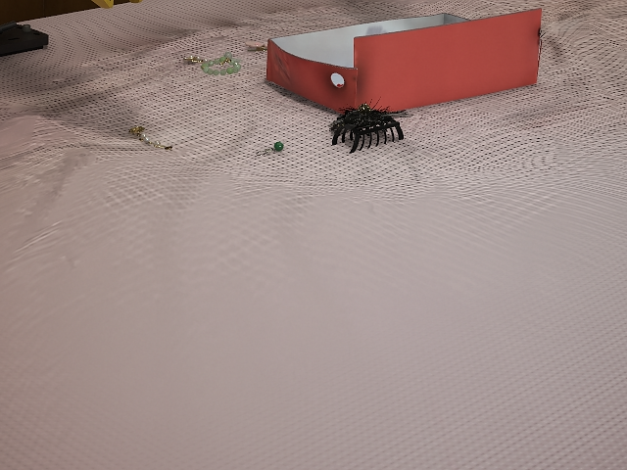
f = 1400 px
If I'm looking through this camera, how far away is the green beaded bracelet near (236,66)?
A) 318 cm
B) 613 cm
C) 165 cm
C) 165 cm
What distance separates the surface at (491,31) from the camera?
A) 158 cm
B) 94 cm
A) 158 cm
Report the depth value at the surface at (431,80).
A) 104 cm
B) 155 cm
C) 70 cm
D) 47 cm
B) 155 cm
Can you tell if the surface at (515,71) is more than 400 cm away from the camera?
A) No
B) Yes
A) No
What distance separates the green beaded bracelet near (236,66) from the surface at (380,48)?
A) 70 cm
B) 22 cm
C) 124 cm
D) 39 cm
B) 22 cm
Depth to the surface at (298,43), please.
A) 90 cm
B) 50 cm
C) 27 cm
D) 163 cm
D) 163 cm
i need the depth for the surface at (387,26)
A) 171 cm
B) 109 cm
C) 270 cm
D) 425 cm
A) 171 cm
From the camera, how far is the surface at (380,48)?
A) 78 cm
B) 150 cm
B) 150 cm
